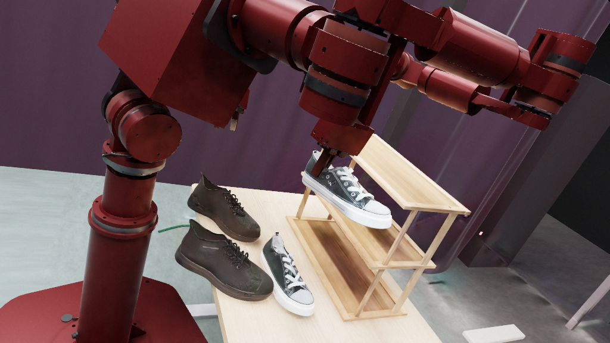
### how far away is the dark sneaker at (242,283) from the camera in this shot
[centimetres]
89.8 cm

### The dark sneaker at (242,283) to pixel (325,277), how far (centimetres)?
28.7 cm

### Can you measure pixel (534,89) to pixel (481,43) (centimetres)?
13.9 cm

### Please tell me the depth of pixel (243,74) as seen from the camera. [centimetres]
67.6 cm

### Pixel (64,341) and pixel (552,53): distance (centimetres)?
129.6 cm

### how far apart pixel (243,74) and pixel (27,327)
[centimetres]
95.7 cm

### Looking at this photo, is pixel (325,277) farther from the camera than pixel (534,89)? Write 1 for yes and 0 for no.
1

